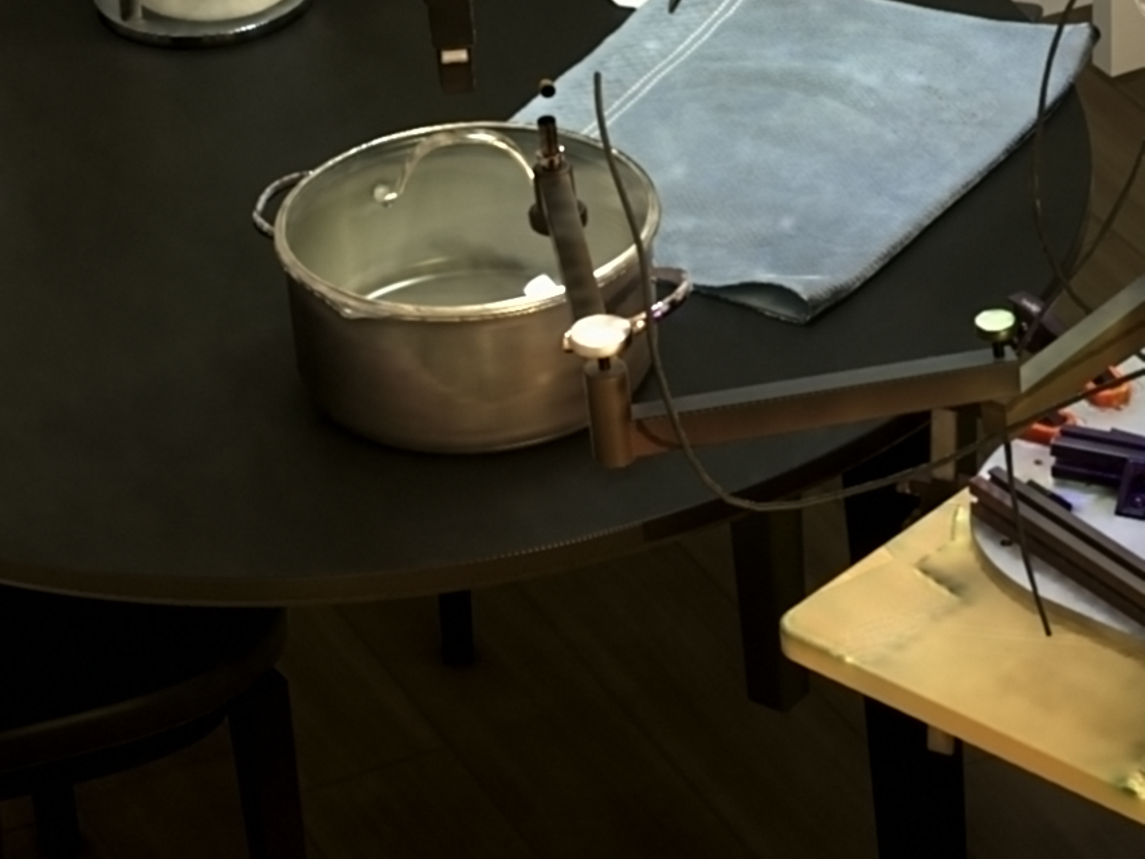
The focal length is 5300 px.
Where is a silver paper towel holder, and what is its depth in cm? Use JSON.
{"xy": [129, 23], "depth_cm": 396.0}
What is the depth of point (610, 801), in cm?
434.6
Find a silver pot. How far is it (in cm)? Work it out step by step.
Pixel: (373, 383)
Edge pixels: (287, 280), (585, 428)
Apparent size = √((585 − 287)² + (428 − 280)²) = 333 px
Actual size ≈ 21.6 cm
Depth = focal length × actual size ÷ apparent size = 5300 × 21.6 ÷ 333 = 343.8 cm
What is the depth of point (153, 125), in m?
3.847
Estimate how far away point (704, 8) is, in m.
3.934
